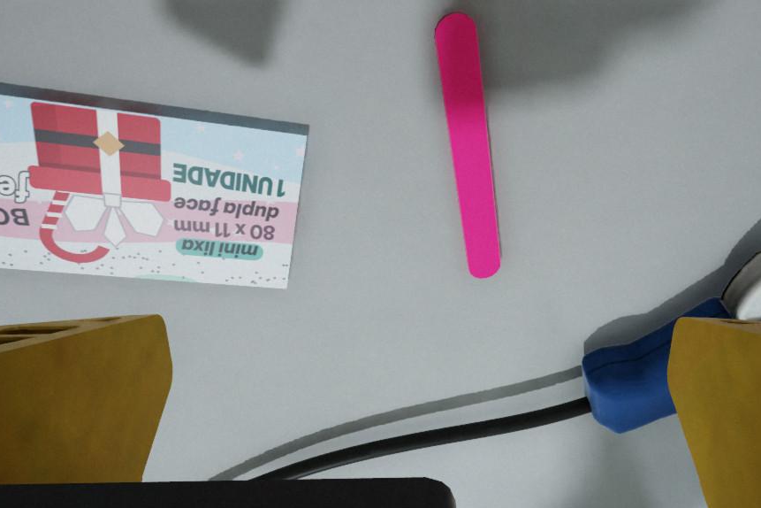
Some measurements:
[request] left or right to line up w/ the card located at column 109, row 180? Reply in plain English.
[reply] In the photo, the card located at column 109, row 180 is found to the left of the gripper.
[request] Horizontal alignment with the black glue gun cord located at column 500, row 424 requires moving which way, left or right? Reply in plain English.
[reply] To line up with the black glue gun cord located at column 500, row 424, the gripper must shift right.
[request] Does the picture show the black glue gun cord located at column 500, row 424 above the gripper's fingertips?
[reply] No.
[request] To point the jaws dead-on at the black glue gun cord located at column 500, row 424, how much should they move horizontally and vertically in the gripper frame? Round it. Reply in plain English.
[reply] The in-plane displacement from the gripper axis to the black glue gun cord located at column 500, row 424 amounts to 3 centimetres to the right and 7 centimetres down.
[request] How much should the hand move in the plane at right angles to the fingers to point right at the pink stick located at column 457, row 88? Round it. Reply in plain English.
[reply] For a straight-on approach to the pink stick located at column 457, row 88, shift the end effector 1 centimetre to the right and 4 centimetres up.
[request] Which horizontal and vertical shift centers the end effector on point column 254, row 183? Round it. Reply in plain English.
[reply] Centering the claw on point column 254, row 183 means moving it 4 centimetres to the left and 2 centimetres up.
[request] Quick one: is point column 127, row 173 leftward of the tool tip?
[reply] yes
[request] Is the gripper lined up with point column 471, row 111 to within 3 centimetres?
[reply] no
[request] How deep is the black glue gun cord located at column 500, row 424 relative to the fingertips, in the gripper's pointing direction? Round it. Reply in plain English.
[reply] Only counting the approach direction, the black glue gun cord located at column 500, row 424 is forward of the fingertip plane by 8 centimetres.
